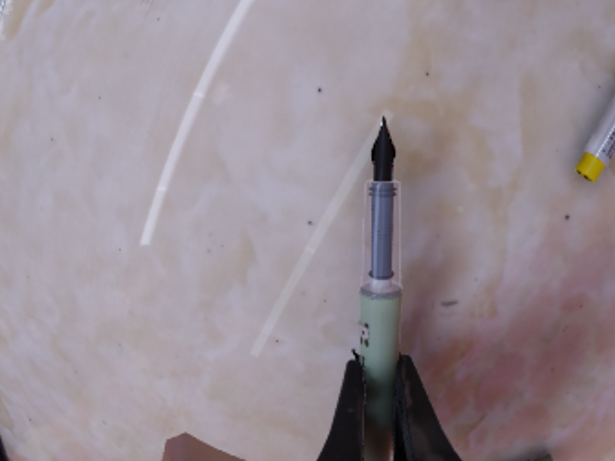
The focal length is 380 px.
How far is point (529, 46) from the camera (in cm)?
10.1
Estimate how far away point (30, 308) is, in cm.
15.3
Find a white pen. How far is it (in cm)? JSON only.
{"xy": [599, 150], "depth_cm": 10.3}
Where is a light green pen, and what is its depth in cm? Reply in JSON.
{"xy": [379, 231], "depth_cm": 9.3}
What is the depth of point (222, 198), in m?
0.126
